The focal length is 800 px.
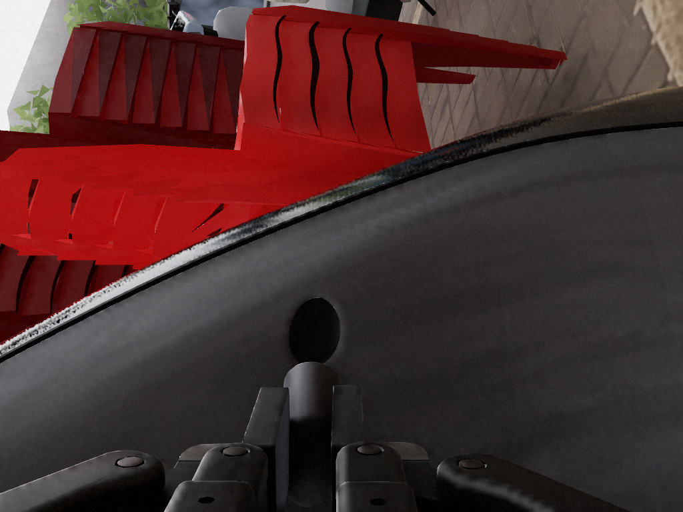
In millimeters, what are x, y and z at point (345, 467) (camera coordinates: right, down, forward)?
(1, 37, 140)

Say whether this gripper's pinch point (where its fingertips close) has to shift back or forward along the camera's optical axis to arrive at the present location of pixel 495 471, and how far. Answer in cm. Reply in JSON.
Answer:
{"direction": "back", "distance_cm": 5.5}

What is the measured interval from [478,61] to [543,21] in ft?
0.91

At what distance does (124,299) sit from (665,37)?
1310 mm

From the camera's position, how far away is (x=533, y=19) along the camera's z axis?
2002mm

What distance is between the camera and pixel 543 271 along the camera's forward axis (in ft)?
0.85

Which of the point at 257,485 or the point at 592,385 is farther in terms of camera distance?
the point at 592,385

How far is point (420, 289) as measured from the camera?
261 millimetres

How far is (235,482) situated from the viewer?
0.12 meters

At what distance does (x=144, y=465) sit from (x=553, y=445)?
6.32 inches

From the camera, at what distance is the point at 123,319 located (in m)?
0.27

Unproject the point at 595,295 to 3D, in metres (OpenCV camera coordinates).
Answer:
(0.081, 0.012, 0.257)

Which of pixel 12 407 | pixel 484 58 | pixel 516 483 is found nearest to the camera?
pixel 516 483

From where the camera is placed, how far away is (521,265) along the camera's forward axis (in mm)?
262

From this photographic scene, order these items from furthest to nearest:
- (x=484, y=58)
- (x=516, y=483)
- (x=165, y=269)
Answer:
(x=484, y=58)
(x=165, y=269)
(x=516, y=483)

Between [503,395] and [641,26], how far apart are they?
1.37 meters

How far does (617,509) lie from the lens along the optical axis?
0.405ft

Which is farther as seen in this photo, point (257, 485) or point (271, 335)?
point (271, 335)

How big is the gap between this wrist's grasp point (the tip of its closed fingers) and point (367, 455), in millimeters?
50

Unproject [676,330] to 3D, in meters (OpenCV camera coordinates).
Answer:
(0.105, 0.023, 0.252)

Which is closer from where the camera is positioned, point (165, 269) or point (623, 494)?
point (623, 494)

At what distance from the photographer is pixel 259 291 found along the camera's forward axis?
263 mm

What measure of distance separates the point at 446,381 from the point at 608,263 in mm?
64

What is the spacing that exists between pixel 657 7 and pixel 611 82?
7.02 inches

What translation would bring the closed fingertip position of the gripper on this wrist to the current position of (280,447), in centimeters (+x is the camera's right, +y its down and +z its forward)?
(-0.5, -0.3, -2.6)

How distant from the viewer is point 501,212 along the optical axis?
269 mm

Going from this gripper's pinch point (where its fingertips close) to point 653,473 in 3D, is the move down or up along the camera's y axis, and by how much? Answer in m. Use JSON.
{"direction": "down", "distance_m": 0.028}
